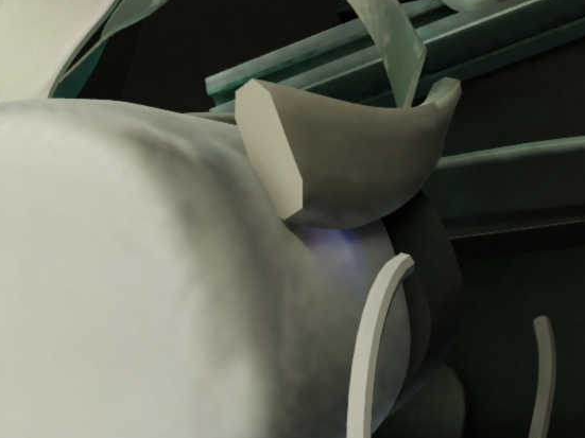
> I want to know how far the spot at pixel (444, 136) is from the camera. Measure in centimeters. Digits only.
33.6
> Tell me the distance from the viewpoint to the spot at pixel (476, 5). Measure in centimeters. Digits only.
46.6
> How far does the spot at pixel (323, 207) lie from the point of view of this shot (centimeters)? Digits only.
26.0
